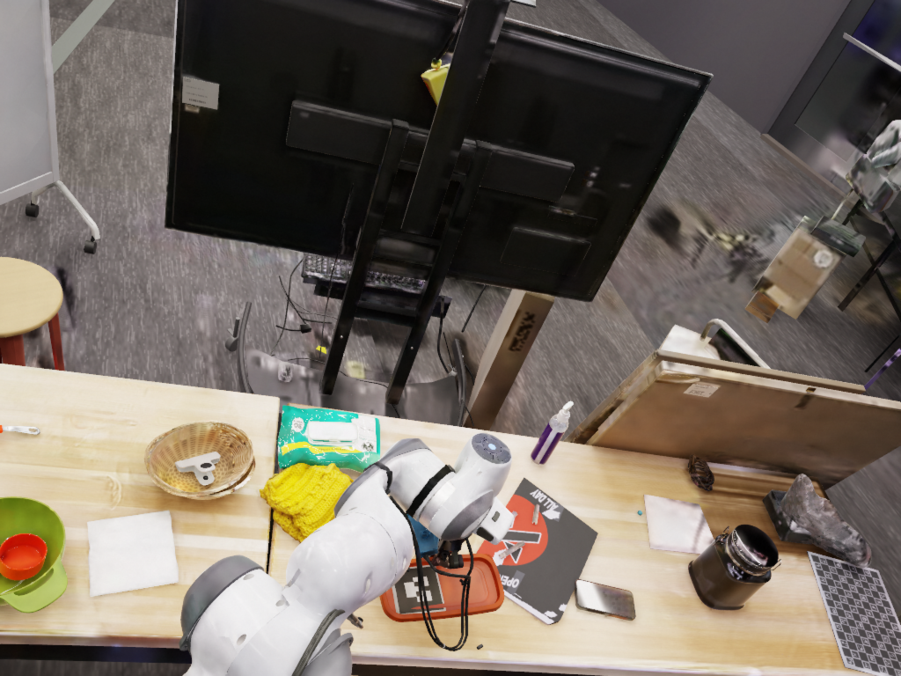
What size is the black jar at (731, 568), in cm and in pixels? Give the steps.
Real span ≈ 21.2 cm
Opposite edges: (700, 600), (766, 534)
Apparent span = √((766 - 700)² + (600 - 534)²) = 93 px
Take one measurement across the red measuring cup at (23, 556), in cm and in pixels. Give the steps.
Real span ≈ 8.0 cm
Opposite edges: (23, 533), (23, 580)
Apparent span = 580 - 533 = 47 px
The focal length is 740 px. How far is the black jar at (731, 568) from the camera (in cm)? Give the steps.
Distance = focal length · real span / apparent span = 740 · 21.2 / 93 = 168.7 cm
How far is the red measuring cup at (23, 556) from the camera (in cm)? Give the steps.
Distance = focal length · real span / apparent span = 740 · 8.0 / 47 = 126.0 cm
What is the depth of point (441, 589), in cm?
137.6
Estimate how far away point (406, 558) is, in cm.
93.5
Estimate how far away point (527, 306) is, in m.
2.737
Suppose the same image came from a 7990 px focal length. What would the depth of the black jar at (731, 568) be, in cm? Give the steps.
Distance = focal length · real span / apparent span = 7990 · 21.2 / 93 = 1821.4 cm
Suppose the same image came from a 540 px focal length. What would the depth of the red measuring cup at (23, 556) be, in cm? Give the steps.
Distance = focal length · real span / apparent span = 540 · 8.0 / 47 = 91.9 cm
